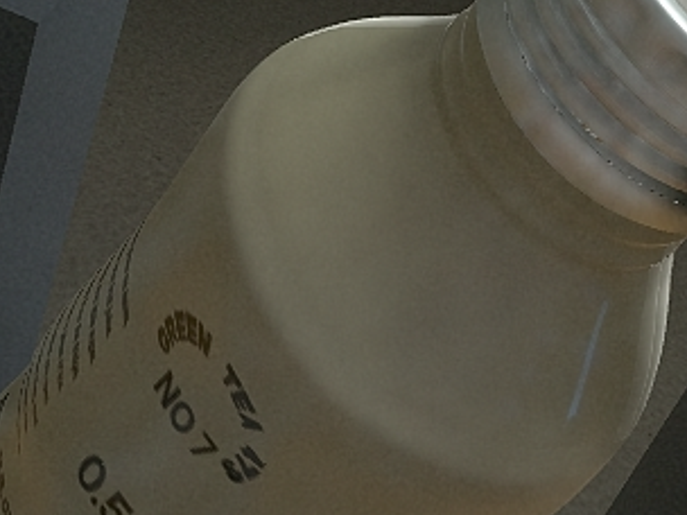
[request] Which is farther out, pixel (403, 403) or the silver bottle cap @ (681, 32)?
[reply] Pixel (403, 403).
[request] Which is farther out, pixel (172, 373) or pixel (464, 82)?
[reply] Pixel (172, 373).
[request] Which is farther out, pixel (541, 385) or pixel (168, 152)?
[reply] Pixel (168, 152).
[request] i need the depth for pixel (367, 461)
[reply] Roughly 15.1 cm.
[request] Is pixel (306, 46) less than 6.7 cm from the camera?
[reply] No.
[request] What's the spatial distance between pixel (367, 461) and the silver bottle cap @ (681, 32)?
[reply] Roughly 5.9 cm.
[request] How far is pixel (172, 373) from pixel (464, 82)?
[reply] Roughly 5.3 cm.
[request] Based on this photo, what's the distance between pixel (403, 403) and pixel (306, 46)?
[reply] Roughly 4.7 cm.
